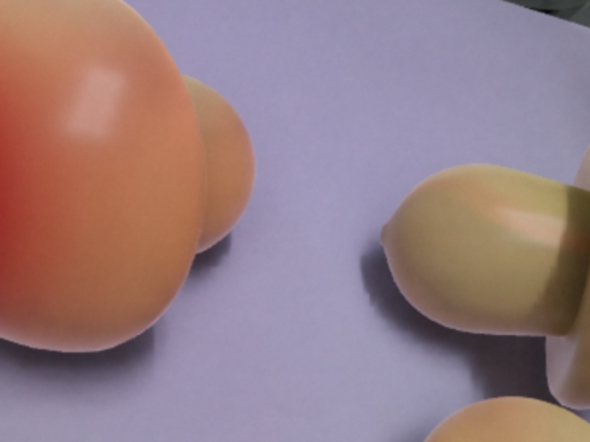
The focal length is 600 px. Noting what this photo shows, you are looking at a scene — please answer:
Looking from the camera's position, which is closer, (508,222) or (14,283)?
(14,283)

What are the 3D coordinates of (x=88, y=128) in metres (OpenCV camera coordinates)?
(-0.029, -0.013, 0.088)

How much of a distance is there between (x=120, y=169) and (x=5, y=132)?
16 millimetres

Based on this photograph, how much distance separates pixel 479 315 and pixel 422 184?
1.35 inches

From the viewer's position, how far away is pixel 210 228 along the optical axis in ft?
0.418

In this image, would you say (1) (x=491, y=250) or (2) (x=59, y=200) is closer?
(2) (x=59, y=200)

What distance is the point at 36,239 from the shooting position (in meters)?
0.088

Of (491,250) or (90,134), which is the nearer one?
(90,134)

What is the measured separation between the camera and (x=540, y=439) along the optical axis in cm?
9.4

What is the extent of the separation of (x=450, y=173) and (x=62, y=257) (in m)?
0.091

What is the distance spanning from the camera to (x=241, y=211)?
0.135 metres

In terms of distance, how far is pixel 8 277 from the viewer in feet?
0.297

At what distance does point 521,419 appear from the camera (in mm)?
99

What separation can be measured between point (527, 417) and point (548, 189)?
0.188 ft

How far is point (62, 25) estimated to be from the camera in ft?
0.302

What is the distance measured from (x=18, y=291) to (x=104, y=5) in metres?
0.046

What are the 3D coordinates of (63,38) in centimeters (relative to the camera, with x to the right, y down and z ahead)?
(-3.4, -2.7, 9.1)

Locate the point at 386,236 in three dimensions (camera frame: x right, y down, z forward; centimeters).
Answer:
(2.3, 0.4, 15.2)

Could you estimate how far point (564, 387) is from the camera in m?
0.128

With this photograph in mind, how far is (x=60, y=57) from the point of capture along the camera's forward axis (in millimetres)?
89

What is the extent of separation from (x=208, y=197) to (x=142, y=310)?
0.098 feet
